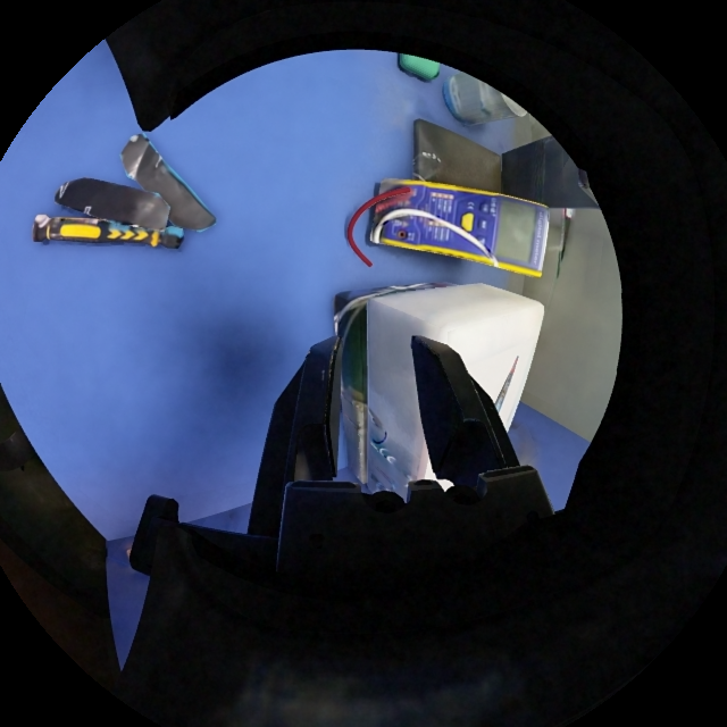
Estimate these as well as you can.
1. Does the camera see the dark gray blade located at [187, 214] from a shorter distance than the spot at [304, 397]? Reply YES or NO.
NO
2. Does the camera see the spot at [484, 559] from a shorter distance than the spot at [474, 152]? Reply YES or NO.
YES
3. Does the camera see the spot at [519, 566] from a shorter distance than the spot at [523, 383]? Reply YES or NO.
YES
4. Check: the spot at [426, 185] nearer than 9.4 cm to camera? Reply YES or NO.
NO
5. I want to know how far the spot at [452, 115] is from the camera. No need to be exact.
22 cm
